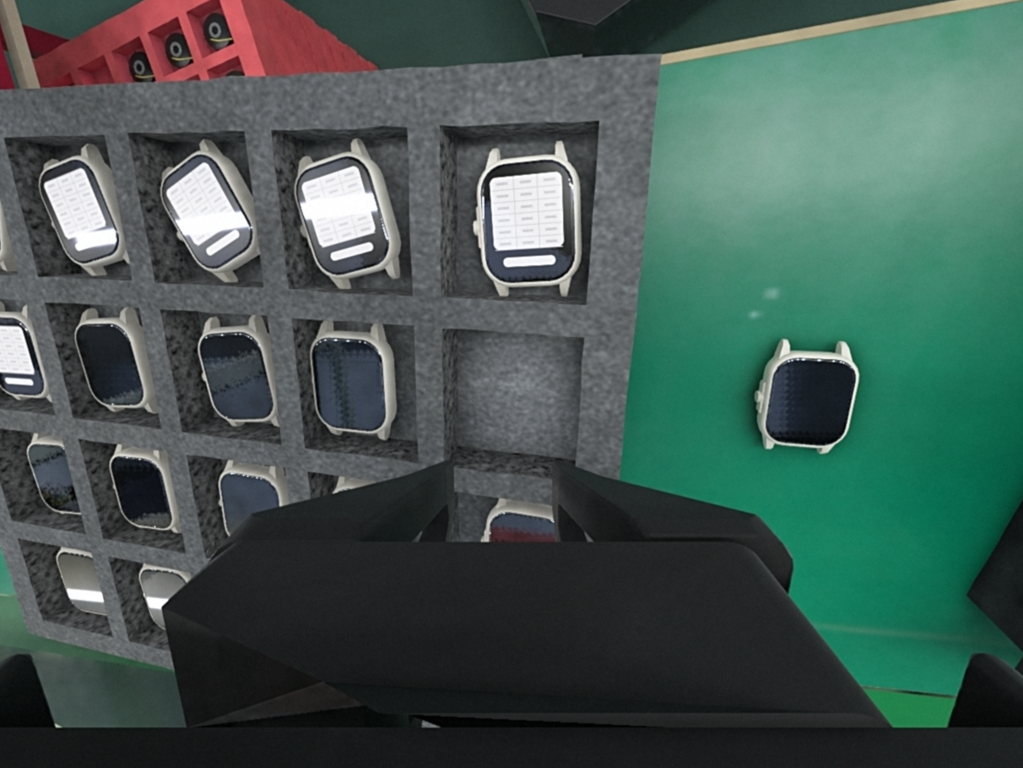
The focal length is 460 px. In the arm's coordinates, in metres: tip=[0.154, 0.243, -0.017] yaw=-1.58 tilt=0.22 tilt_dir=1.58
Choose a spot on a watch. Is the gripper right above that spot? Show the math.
Watch: at (518, 199)
Going straight down, the gripper lands at: (536, 401)
Gap right in the image ≈ -0.007 m
Gap up in the image ≈ 0.084 m
Image right, in the arm's axes = (cos(yaw), sin(yaw)) = (cos(-1.58), sin(-1.58)) = (-0.009, -1.000)
Image up, in the arm's axes = (-sin(yaw), cos(yaw)) = (1.000, -0.009)
Move = gap right × image right + gap up × image up = -0.007 × (-0.009, -1.000) + 0.084 × (1.000, -0.009) = (0.084, 0.006) m
Goal = tip + move = (0.154, 0.243) + (0.084, 0.006) = (0.238, 0.249) m
Distance to move = √(0.084² + 0.006²) = 0.084 m
Lined up (within 0.02 m)? 0.084 ≥ 0.02, so no
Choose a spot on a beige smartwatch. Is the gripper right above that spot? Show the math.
Beige smartwatch: at (351, 378)
Going straight down, the gripper lands at: (536, 401)
Gap right in the image ≈ -0.083 m
Gap up in the image ≈ 0.009 m
Image right, in the arm's axes = (cos(yaw), sin(yaw)) = (cos(-1.58), sin(-1.58)) = (-0.009, -1.000)
Image up, in the arm's axes = (-sin(yaw), cos(yaw)) = (1.000, -0.009)
Move = gap right × image right + gap up × image up = -0.083 × (-0.009, -1.000) + 0.009 × (1.000, -0.009) = (0.010, 0.083) m
Goal = tip + move = (0.154, 0.243) + (0.010, 0.083) = (0.164, 0.326) m
Distance to move = √(0.010² + 0.083²) = 0.084 m
Lined up (within 0.02 m)? 0.084 ≥ 0.02, so no
